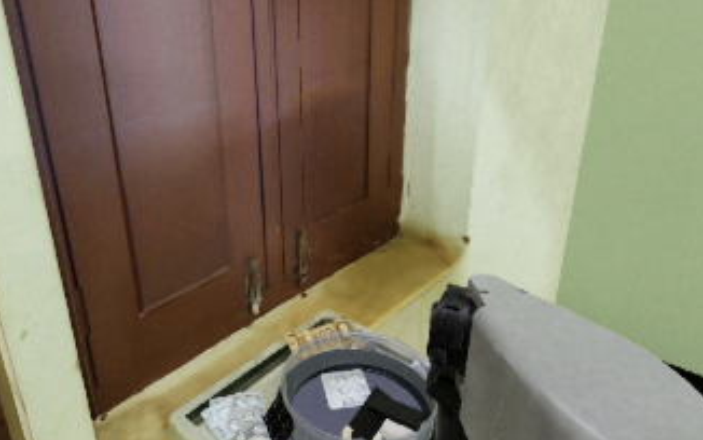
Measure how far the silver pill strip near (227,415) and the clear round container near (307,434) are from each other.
120 mm.
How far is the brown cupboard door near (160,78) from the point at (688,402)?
677 mm.
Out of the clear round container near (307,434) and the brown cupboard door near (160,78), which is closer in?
The clear round container.
